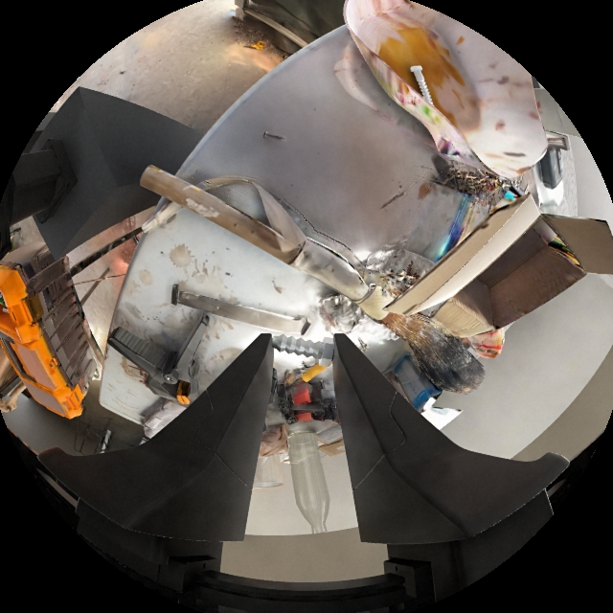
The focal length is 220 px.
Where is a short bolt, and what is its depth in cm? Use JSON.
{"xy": [324, 355], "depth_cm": 7.7}
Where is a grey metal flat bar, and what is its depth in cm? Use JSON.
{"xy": [276, 325], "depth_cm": 23.5}
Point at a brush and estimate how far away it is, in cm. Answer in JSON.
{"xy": [342, 277], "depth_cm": 18.3}
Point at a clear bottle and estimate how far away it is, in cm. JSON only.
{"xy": [306, 495], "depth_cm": 30.1}
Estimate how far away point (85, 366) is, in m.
0.378
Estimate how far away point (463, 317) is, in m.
0.196
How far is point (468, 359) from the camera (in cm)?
23.6
